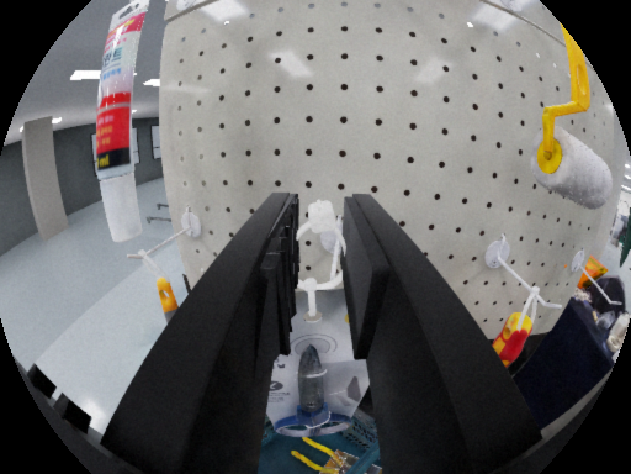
The left/right gap between the gripper fingers and the paint roller measures 141 millimeters right.
Along the gripper's pointing direction, the paint roller lies ahead of the fingertips by 10 millimeters.
In the wrist camera frame, the gripper points at the paint roller by going up.
